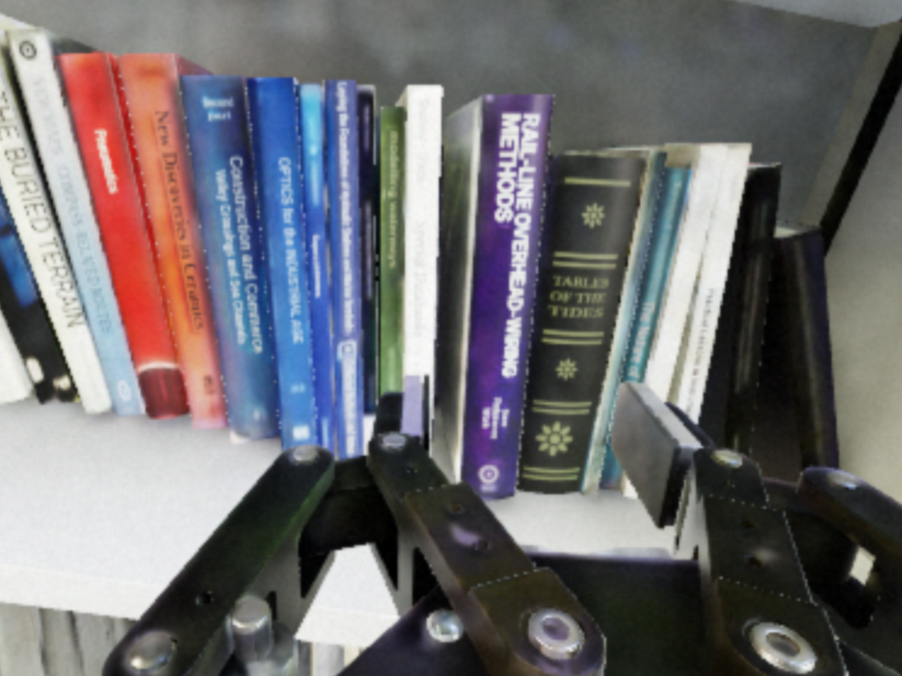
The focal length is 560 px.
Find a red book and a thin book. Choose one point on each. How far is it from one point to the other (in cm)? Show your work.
Red book: at (93, 86), depth ≈ 31.3 cm
Thin book: at (646, 216), depth ≈ 33.2 cm
Difference in the image plane ≈ 32.7 cm
Depth difference = 33.2 - 31.3 = 1.9 cm
Distance = √(difference in the image plane² + depth difference²) = √(32.7² + 1.9²) = 32.8 cm
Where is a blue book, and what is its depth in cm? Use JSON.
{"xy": [282, 209], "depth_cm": 31.3}
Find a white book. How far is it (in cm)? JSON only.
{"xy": [423, 170], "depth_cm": 31.1}
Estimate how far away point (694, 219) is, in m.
0.34
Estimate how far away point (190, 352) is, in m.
0.36
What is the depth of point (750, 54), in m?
0.46
